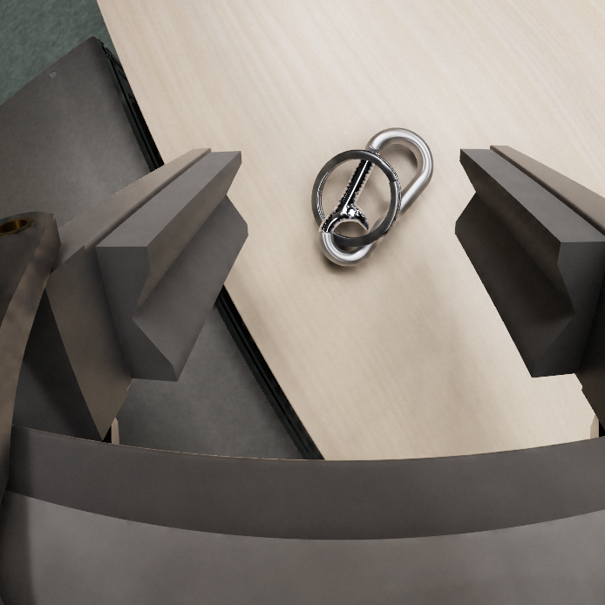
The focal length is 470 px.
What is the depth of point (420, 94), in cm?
15.6
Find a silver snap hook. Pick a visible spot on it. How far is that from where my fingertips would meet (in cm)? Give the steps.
Where the fingertips would meet: at (351, 188), depth ≈ 11.1 cm
Silver snap hook: at (405, 137), depth ≈ 14.4 cm
Forward = object depth - fingertip depth = 14.4 - 11.1 = 3.3 cm
Right of the fingertips ≈ 1.8 cm
Down from the fingertips ≈ -2.0 cm
Straight-line distance = √(forward² + right² + down²) = √(3.3² + 1.8² + (-2.0)²) = 4.3 cm
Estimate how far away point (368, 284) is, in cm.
14.6
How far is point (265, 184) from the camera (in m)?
0.152
